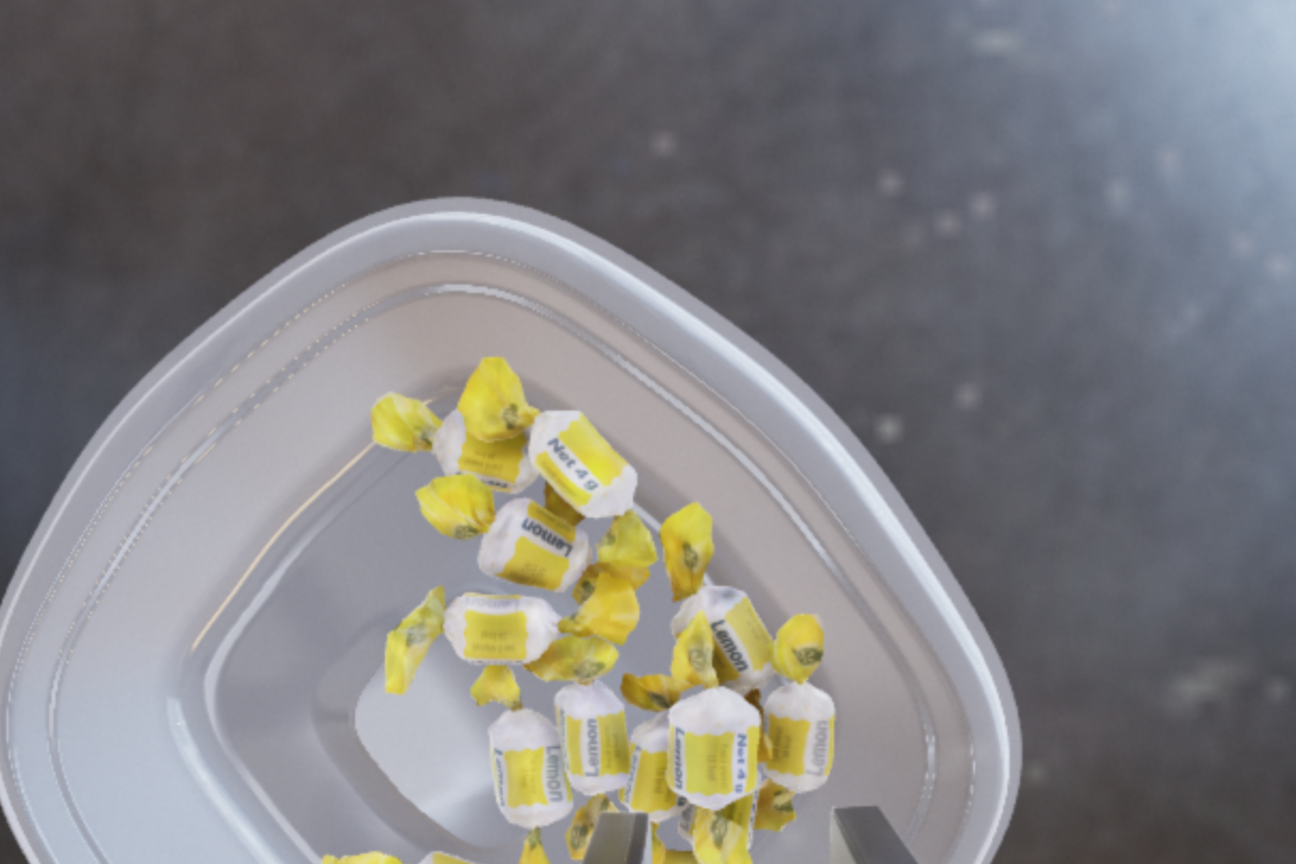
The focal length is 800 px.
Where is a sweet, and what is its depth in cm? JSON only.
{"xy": [717, 751], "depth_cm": 14.7}
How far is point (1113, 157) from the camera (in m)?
0.208
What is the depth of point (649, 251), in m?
0.184
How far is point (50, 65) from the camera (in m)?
0.164
